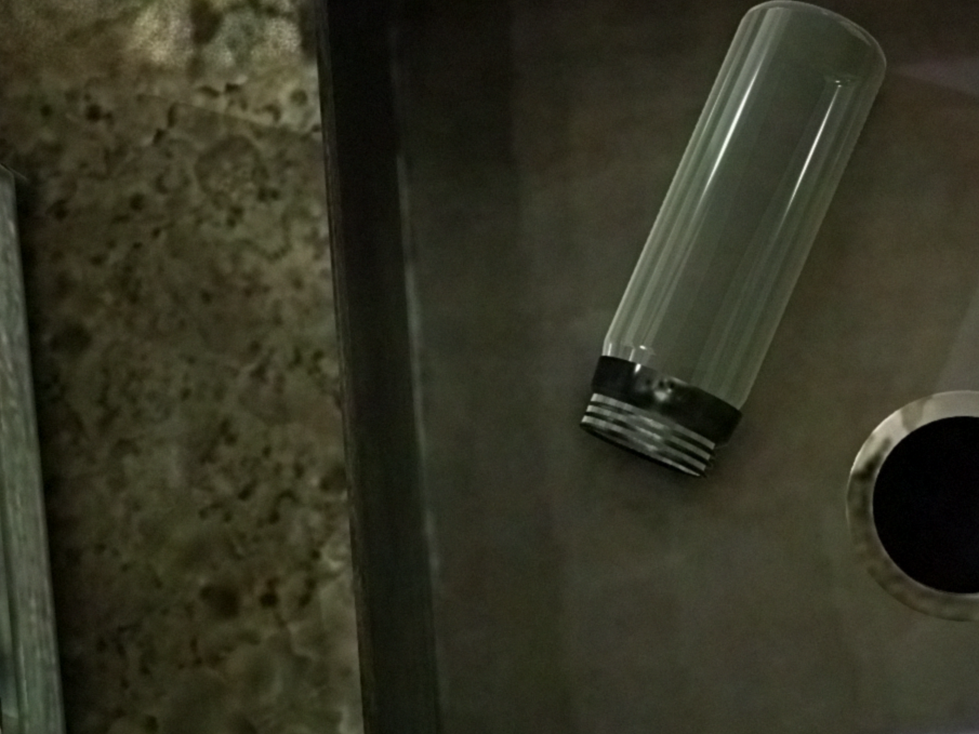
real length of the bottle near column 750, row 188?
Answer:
~206 mm.
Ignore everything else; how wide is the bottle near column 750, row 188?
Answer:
~67 mm.
